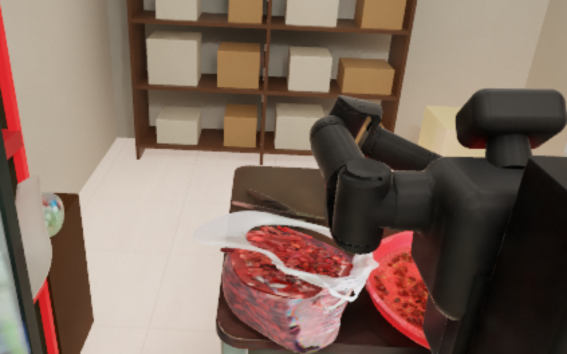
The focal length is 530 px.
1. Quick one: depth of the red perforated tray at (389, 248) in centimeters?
Approx. 151.0cm
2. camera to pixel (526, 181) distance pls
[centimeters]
Approx. 69.1cm
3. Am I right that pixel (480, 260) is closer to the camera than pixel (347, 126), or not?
Yep
